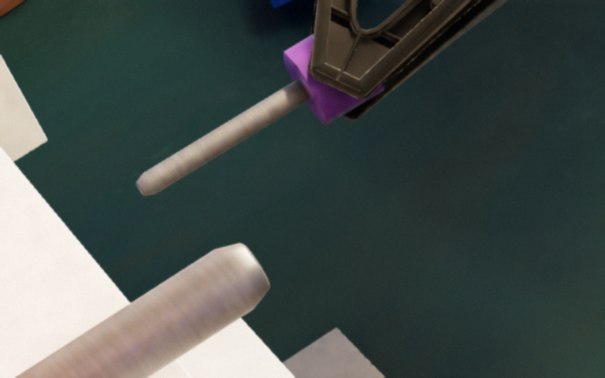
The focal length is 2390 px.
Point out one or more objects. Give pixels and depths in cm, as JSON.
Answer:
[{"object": "peg", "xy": [218, 139], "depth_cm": 59.1}]

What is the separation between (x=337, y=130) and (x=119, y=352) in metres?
0.544

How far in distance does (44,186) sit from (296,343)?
0.160 m

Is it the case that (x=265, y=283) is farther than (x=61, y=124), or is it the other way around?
(x=61, y=124)

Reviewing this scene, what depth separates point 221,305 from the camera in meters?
0.263

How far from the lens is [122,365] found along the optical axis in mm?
261

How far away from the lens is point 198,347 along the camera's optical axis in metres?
0.313

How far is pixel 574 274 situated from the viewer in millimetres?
697

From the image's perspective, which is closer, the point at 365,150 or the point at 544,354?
the point at 544,354

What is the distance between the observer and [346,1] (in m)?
0.589

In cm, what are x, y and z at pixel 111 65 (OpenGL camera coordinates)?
(-7.1, 4.6, -89.3)

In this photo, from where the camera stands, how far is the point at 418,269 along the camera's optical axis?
28.61 inches

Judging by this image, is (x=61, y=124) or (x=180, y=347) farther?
(x=61, y=124)

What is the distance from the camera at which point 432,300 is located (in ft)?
2.338

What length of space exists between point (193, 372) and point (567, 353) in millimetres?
373

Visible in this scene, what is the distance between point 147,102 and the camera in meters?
0.863

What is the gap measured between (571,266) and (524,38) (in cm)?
12.6

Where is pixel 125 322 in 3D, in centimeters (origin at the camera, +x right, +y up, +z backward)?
(-1.9, -1.5, -26.2)
